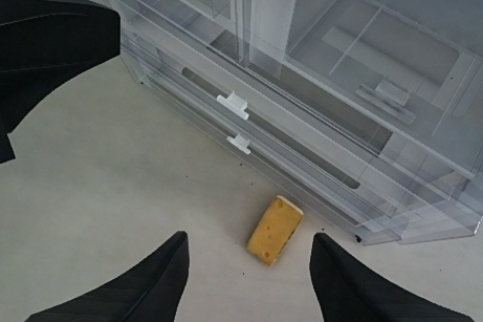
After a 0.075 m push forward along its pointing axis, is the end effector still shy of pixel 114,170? yes
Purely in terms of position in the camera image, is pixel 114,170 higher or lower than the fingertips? higher
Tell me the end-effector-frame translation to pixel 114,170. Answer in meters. left: 0.155, down: 0.016, forward: 0.175
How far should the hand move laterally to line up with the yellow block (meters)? right: 0.028
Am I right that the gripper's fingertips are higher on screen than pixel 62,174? no
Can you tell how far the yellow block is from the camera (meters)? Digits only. 0.246
